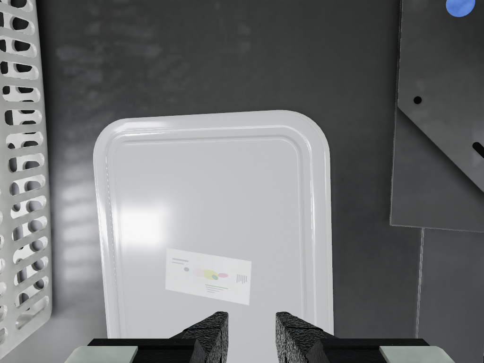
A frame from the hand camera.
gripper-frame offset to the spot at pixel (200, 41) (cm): left: 3 / up: 14 / forward: 10
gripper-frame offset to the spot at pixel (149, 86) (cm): left: 6 / up: 11 / forward: 12
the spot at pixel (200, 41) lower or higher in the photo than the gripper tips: higher
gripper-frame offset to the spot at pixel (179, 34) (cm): left: 4 / up: 15 / forward: 11
